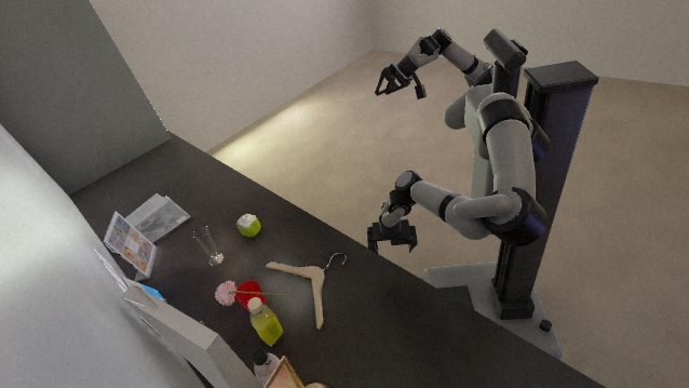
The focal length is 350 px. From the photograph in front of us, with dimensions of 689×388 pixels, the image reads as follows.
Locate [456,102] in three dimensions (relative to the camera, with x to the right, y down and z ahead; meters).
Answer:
(0.344, -0.283, 1.067)

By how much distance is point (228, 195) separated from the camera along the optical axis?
4.977ft

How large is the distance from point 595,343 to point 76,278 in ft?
6.09

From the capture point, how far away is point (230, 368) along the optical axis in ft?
2.17

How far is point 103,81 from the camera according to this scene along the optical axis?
1.71 meters

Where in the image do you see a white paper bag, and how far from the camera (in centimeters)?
(223, 373), 64.5 centimeters

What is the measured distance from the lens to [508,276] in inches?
51.29

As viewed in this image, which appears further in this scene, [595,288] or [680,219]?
[680,219]

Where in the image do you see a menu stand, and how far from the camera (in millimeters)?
(139, 246), 1252 millimeters

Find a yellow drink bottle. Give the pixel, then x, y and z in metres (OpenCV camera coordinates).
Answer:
(270, 324), at (-0.194, 0.341, 0.906)

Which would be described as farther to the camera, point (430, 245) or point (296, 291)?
point (430, 245)

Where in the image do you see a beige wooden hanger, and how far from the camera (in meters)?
(308, 272), 1.112 meters

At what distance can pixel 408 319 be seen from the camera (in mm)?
943

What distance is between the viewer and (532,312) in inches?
55.16

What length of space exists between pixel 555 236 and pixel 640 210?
20.41 inches

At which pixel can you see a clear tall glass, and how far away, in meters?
(215, 257), 1.213 meters

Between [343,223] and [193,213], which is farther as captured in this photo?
[343,223]

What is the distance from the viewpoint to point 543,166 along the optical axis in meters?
0.95

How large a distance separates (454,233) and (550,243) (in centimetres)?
50.6

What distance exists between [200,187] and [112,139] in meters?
0.65

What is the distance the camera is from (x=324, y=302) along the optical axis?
1.03 meters

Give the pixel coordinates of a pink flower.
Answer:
(225,294)

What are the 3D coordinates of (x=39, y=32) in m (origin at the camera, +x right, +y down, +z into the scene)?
(-1.306, -0.689, 1.482)
